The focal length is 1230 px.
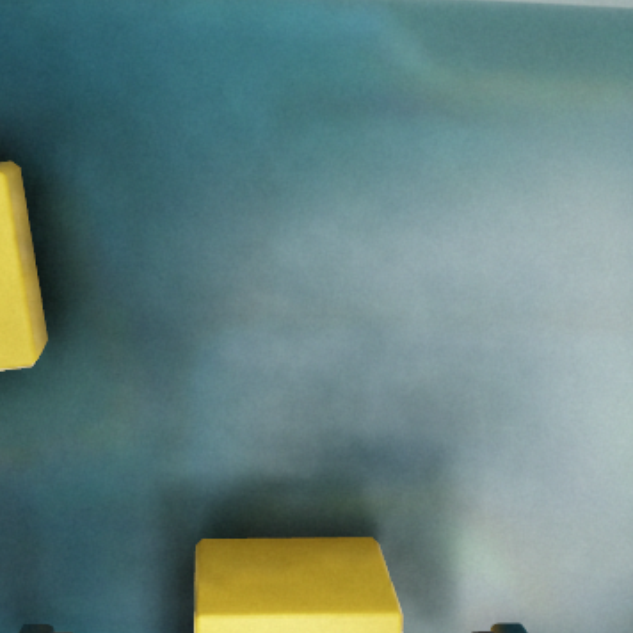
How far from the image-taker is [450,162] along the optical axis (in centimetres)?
18.4

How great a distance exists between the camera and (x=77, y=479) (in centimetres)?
19.0

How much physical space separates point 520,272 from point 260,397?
0.143 ft

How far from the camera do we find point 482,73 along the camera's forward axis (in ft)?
0.595

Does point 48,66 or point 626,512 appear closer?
point 48,66

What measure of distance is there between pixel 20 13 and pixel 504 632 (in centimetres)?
11.0

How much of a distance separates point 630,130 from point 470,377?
0.143 feet

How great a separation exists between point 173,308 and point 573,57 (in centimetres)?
6.9

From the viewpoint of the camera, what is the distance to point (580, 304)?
7.50 inches

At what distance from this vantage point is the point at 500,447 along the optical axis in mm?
195

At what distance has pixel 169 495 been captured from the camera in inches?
7.54

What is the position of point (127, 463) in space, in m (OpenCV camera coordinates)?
(-0.029, 0.023, 0.190)

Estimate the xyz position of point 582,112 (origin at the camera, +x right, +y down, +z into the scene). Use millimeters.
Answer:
(39, -30, 184)

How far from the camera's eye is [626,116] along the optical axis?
0.606ft

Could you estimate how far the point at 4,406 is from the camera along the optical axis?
186 mm

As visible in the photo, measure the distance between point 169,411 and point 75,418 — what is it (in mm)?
15

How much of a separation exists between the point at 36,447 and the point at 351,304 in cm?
5.3

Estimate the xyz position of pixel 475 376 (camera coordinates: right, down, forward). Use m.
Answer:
(0.024, 0.009, 0.192)

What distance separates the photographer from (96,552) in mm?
193

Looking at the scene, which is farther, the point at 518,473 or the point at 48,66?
the point at 518,473
